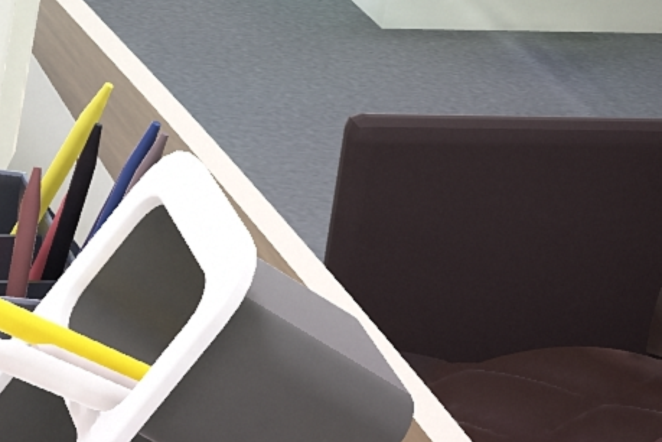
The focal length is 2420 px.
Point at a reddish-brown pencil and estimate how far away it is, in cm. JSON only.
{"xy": [25, 214], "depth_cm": 85.6}
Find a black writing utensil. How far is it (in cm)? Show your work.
Location: (80, 194)
Edges: (50, 280), (99, 122)
Size in the image = √((99 - 50)² + (280 - 122)²) = 165 px
Actual size ≈ 6.2 cm
Depth = focal length · actual size / size in the image = 2420 · 6.2 / 165 = 90.9 cm
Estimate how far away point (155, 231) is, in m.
0.808
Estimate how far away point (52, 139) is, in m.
1.367
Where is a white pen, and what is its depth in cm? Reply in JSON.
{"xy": [62, 382], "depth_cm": 72.7}
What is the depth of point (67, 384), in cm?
72.8
